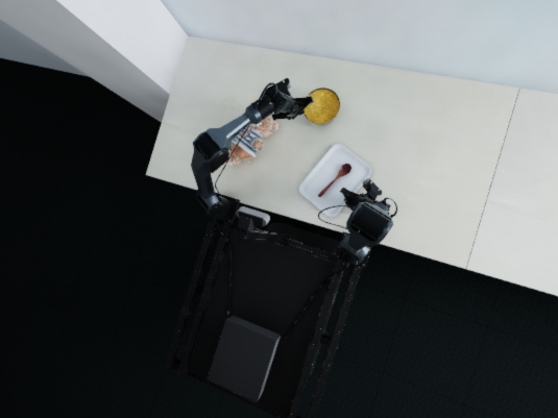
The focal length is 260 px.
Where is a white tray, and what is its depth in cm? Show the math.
Location: (321, 179)
Edges: (313, 205), (355, 155)
Size in the image = sqrt((355 - 313)^2 + (205 - 155)^2) = 65 px
Real size ≈ 26.8 cm
Depth = focal length * real size / size in the image = 260 * 26.8 / 65 = 107.2 cm
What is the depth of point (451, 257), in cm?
100.9
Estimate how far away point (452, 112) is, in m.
1.041
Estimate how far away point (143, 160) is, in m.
2.189
